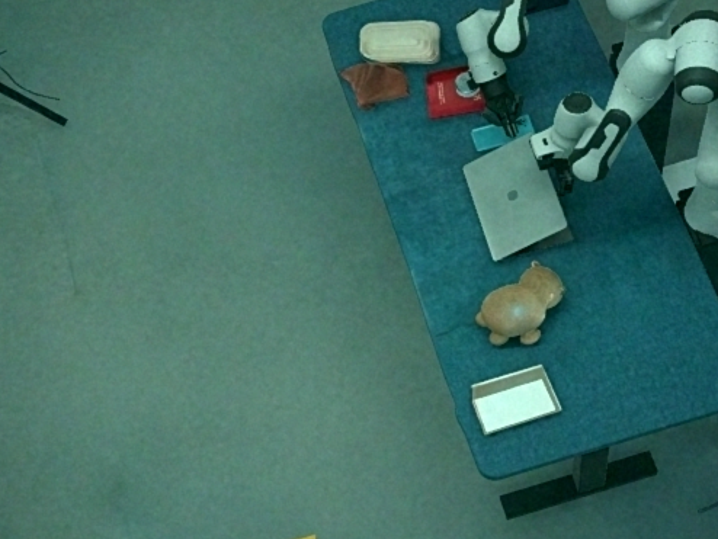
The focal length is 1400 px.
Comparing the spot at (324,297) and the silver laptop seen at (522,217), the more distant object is the spot at (324,297).
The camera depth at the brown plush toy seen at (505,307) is 343 cm.
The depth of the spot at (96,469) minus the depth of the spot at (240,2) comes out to -80 cm.
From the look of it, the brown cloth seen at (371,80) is 393 cm from the camera.
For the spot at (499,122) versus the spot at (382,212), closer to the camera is the spot at (499,122).
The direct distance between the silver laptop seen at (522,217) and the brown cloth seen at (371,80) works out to 64 cm.
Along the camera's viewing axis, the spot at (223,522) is 413 cm out.
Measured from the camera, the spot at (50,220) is 471 cm away.
